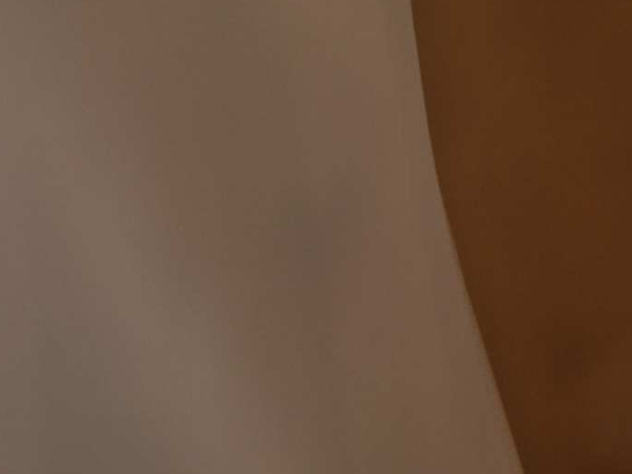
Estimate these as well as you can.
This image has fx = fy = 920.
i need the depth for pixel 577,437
117 mm.
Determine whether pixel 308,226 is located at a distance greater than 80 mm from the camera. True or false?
False
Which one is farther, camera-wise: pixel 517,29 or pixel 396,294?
Pixel 517,29 is the farther one.
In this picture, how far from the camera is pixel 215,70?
About 62 mm.
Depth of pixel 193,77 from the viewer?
It's roughly 61 mm from the lens.
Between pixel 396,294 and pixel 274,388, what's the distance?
It's about 11 mm.
